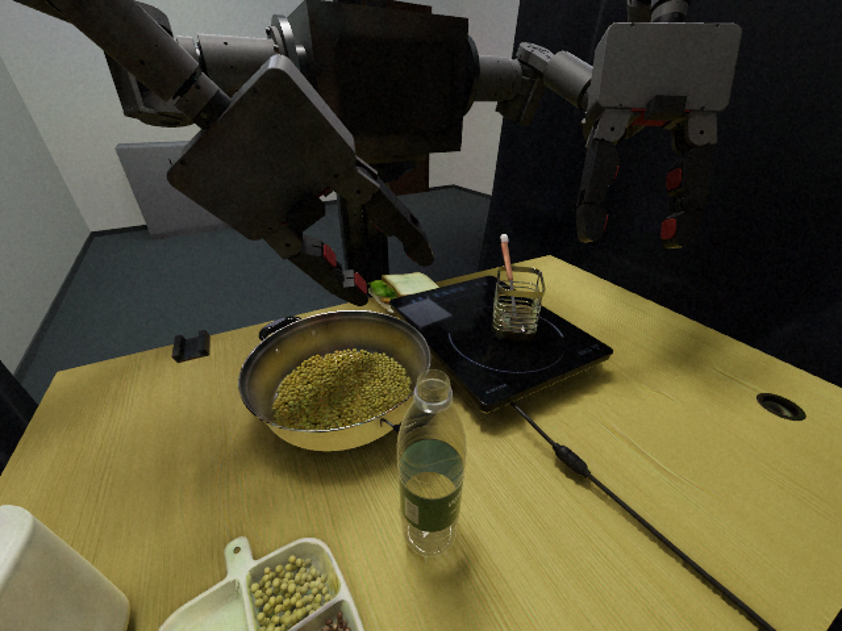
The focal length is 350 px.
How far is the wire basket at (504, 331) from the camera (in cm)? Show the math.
Physical span ≈ 7.7 cm
Edge pixels: (494, 300), (542, 305)
Span in the image = √((542 - 494)² + (305 - 300)²) = 48 px
Distance = focal length · physical span / span in the image = 350 · 7.7 / 48 = 56.1 cm
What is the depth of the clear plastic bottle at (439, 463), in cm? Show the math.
Physical span ≈ 5.9 cm
Edge pixels: (397, 463), (465, 463)
Span in the image = 465 - 397 = 68 px
Distance = focal length · physical span / span in the image = 350 · 5.9 / 68 = 30.4 cm
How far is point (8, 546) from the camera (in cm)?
22.3
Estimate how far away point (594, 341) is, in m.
0.613
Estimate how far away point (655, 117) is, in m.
0.488
